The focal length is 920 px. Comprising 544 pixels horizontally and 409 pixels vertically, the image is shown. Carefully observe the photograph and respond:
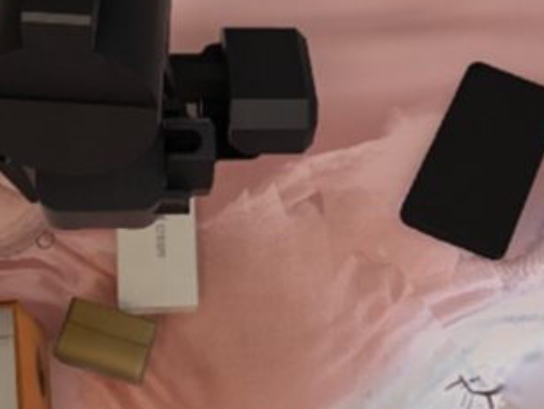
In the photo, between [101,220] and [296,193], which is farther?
[296,193]

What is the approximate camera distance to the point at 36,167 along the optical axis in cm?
28.6

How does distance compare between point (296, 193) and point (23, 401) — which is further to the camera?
point (296, 193)

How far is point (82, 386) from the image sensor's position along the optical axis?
0.640 metres

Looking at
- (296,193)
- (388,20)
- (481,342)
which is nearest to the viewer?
(481,342)

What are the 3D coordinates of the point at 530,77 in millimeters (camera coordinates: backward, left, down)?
(-683, -190, -94)

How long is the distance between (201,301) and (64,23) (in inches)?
17.45

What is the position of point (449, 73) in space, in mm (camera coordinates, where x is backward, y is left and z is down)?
(-676, -129, -96)

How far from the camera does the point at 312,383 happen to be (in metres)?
0.609

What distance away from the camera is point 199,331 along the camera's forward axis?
2.164 feet

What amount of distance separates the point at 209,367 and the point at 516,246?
0.224m

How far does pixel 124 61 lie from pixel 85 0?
2.1 cm

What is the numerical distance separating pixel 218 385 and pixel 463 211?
0.674 feet

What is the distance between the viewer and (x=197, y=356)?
65.5 cm

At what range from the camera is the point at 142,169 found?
34.2 cm

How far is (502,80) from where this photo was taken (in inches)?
26.44

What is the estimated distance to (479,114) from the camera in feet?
2.151
